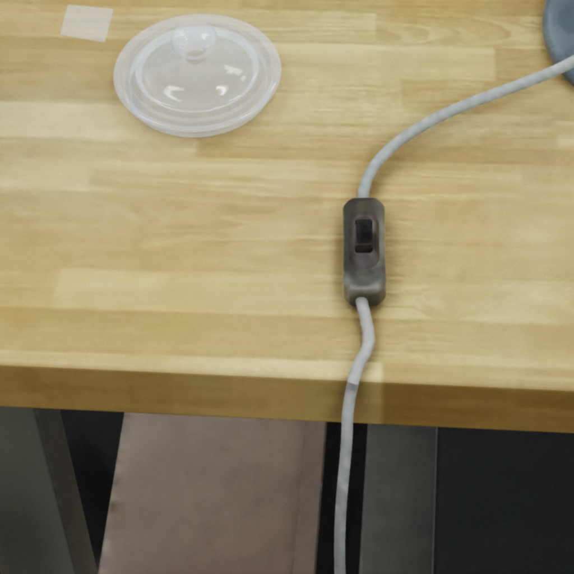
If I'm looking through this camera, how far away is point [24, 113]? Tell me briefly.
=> Maybe 972 millimetres.
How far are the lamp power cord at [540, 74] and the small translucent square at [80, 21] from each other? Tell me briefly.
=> 269 millimetres
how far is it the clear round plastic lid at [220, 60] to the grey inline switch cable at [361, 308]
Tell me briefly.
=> 184 millimetres or so.
